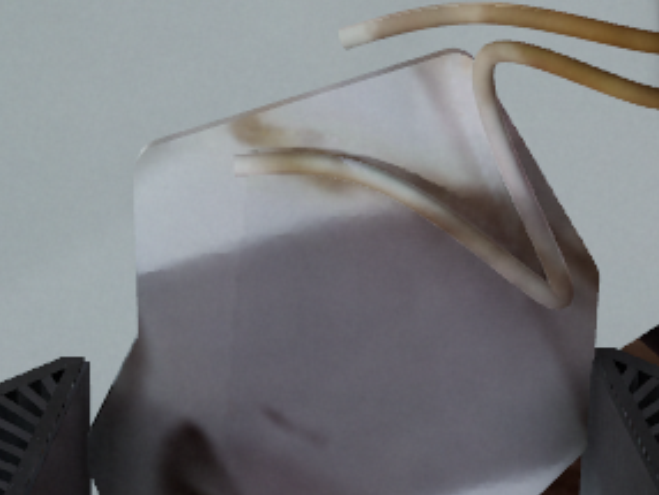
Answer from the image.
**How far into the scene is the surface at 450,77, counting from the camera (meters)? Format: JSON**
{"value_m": 0.155}

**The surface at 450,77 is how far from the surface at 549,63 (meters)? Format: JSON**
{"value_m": 0.010}

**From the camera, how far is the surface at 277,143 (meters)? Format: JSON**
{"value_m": 0.157}

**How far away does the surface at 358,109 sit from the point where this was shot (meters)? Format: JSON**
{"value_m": 0.156}

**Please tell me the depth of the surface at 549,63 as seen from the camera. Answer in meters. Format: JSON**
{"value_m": 0.151}

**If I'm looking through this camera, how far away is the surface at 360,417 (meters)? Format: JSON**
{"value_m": 0.166}

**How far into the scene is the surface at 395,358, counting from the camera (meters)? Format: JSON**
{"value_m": 0.164}

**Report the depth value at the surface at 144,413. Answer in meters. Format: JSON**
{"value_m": 0.166}

